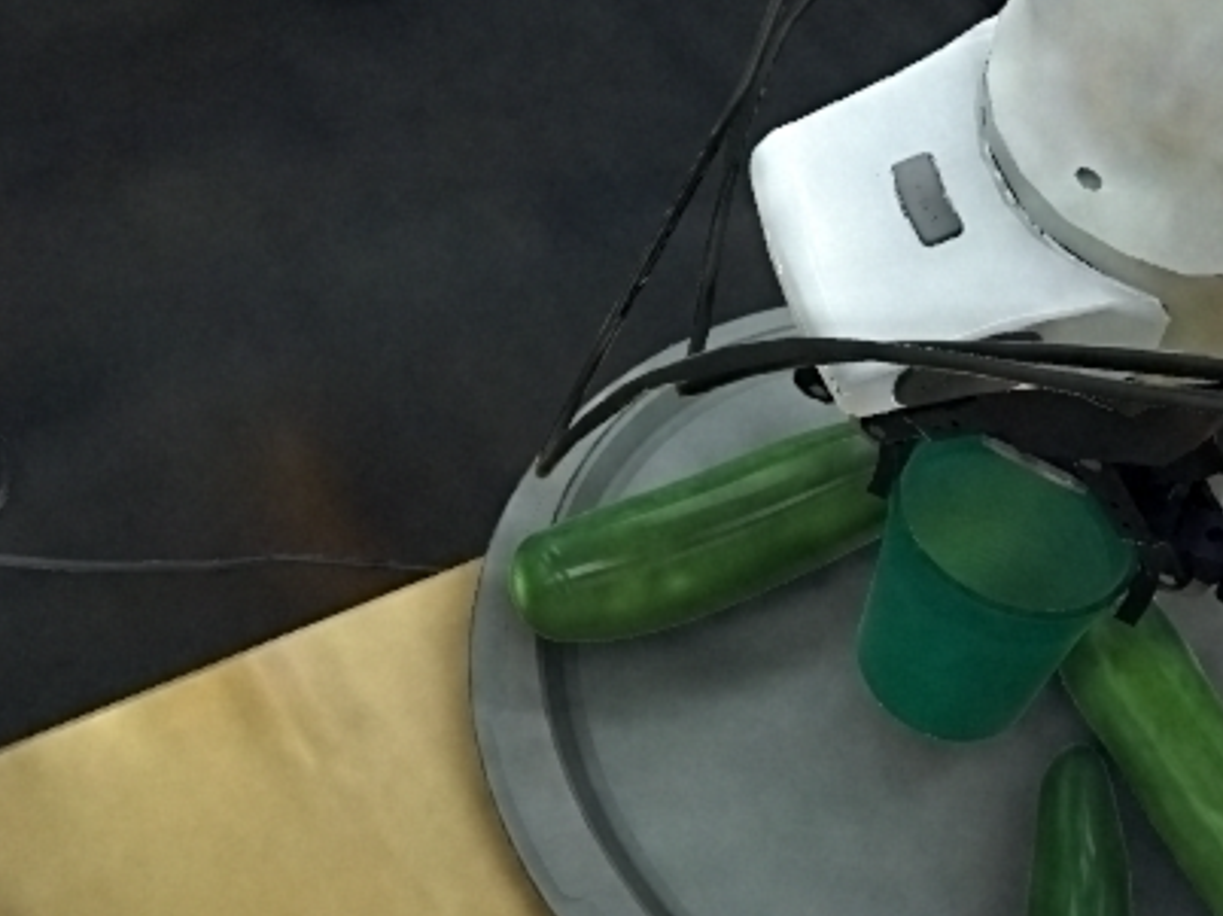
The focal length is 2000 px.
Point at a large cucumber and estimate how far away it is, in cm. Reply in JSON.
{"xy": [725, 515], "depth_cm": 64.3}
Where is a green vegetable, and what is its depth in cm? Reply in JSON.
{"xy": [1081, 865], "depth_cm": 58.9}
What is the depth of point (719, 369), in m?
0.41
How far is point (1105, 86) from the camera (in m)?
0.36
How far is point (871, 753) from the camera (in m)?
0.64
